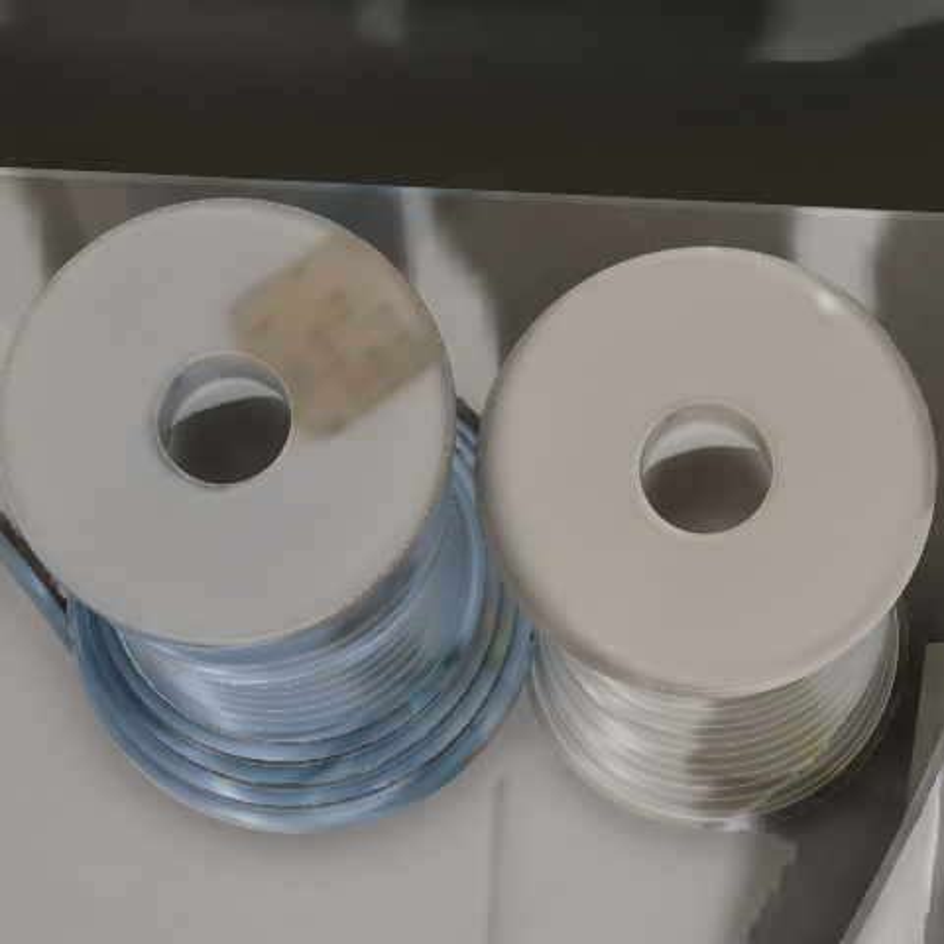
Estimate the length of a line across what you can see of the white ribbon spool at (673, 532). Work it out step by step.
True span: about 5.1 cm
Edges: (475, 498), (912, 574)
Apparent span = sqrt((912 - 475)^2 + (574 - 498)^2) = 444 px
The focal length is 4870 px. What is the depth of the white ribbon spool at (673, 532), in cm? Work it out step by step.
Depth = focal length * true span / apparent span = 4870 * 5.1 / 444 = 55.9 cm
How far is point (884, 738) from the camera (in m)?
0.664
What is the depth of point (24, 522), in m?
0.562
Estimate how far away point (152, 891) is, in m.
0.660
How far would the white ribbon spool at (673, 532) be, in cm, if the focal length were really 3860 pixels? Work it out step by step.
Depth = focal length * true span / apparent span = 3860 * 5.1 / 444 = 44.3 cm
